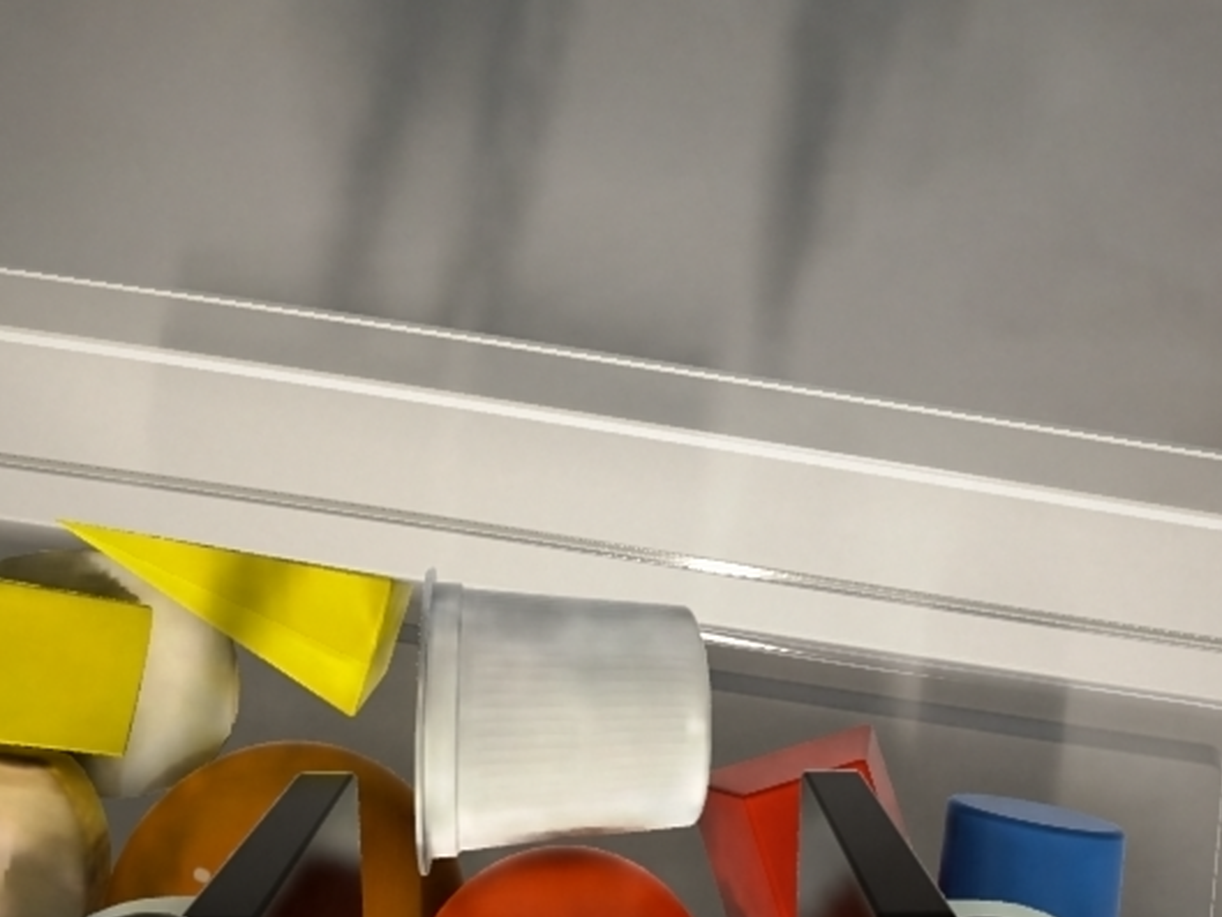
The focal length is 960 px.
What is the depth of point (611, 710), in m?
0.15
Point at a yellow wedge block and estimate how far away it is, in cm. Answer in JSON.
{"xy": [280, 610], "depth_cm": 16.2}
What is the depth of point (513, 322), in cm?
20.0
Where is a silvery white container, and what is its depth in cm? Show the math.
Pixel: (608, 696)
Edge pixels: (415, 720), (710, 720)
Size in the image = 710 - 415 = 295 px
Real size ≈ 4.5 cm
Distance = focal length * real size / size in the image = 960 * 4.5 / 295 = 14.6 cm
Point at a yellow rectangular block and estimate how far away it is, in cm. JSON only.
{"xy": [12, 687], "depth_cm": 17.6}
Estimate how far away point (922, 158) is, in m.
0.20
